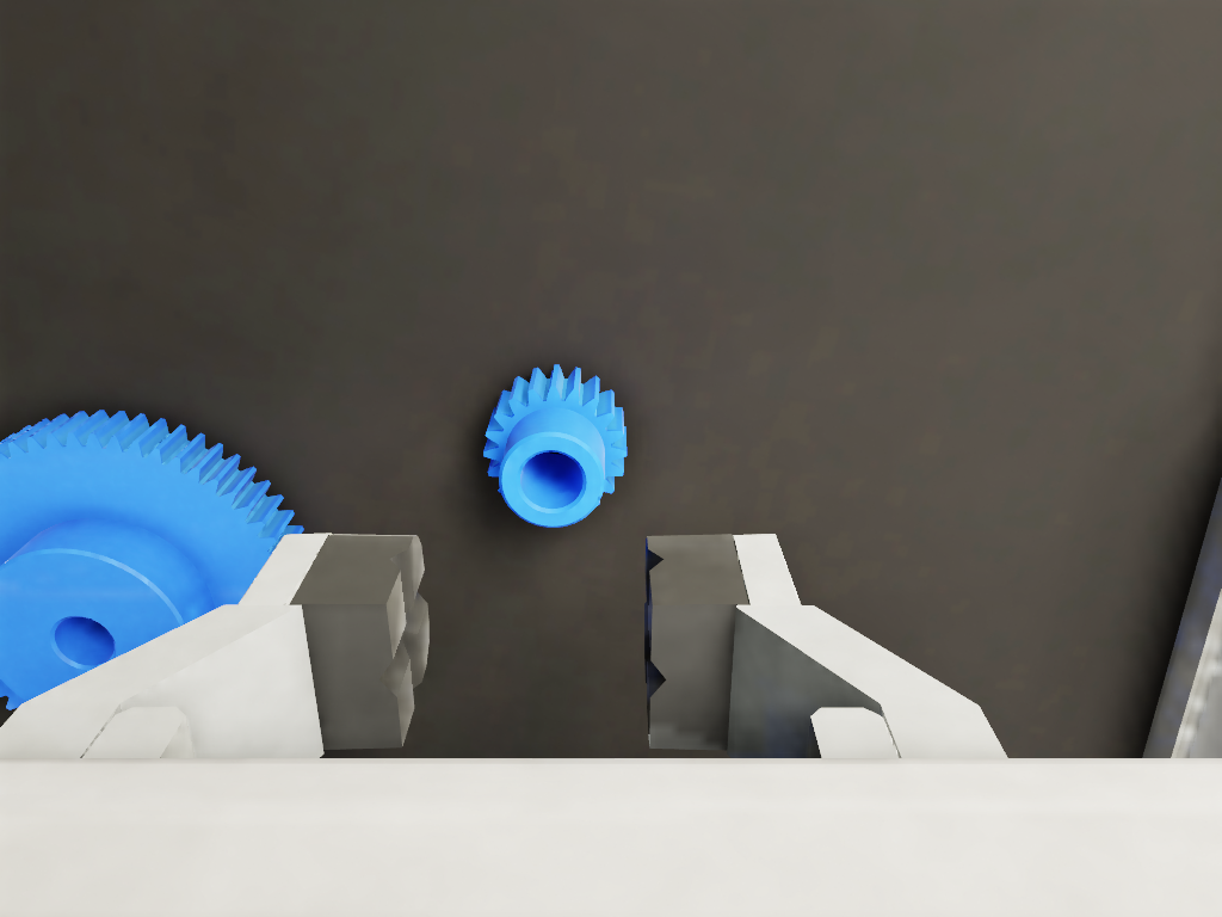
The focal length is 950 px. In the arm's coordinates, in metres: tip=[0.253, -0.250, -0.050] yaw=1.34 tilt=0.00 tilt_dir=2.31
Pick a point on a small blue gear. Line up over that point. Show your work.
Small blue gear: at (541, 502)
Where the gripper would land: (556, 429)
Error right in the image ≈ -0.001 m
Error up in the image ≈ -0.004 m
Image right, in the arm's axes = (cos(yaw), sin(yaw)) = (cos(1.34), sin(1.34)) = (0.229, 0.973)
Image up, in the arm's axes = (-sin(yaw), cos(yaw)) = (-0.973, 0.229)
Move = error right × image right + error up × image up = -0.001 × (0.229, 0.973) + (-0.004) × (-0.973, 0.229) = (0.004, -0.002) m
New position = tip + move = (0.253, -0.250) + (0.004, -0.002) = (0.257, -0.252) m
Distance to move = √(0.004² + (-0.002)²) = 0.004 m
Already lined up (within 0.02 m)? 0.004 < 0.02, so yes
